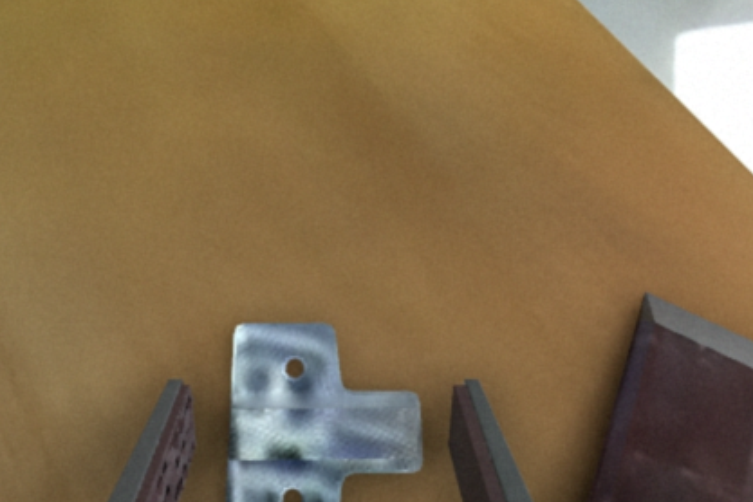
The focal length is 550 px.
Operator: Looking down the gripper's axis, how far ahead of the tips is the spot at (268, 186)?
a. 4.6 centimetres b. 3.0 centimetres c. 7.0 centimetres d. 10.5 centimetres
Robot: a. 4.6 centimetres
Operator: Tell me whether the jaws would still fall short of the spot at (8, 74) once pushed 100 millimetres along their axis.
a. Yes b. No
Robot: b. No
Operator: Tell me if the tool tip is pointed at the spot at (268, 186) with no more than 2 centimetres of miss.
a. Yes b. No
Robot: b. No
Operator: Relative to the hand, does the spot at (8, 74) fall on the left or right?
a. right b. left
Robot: b. left
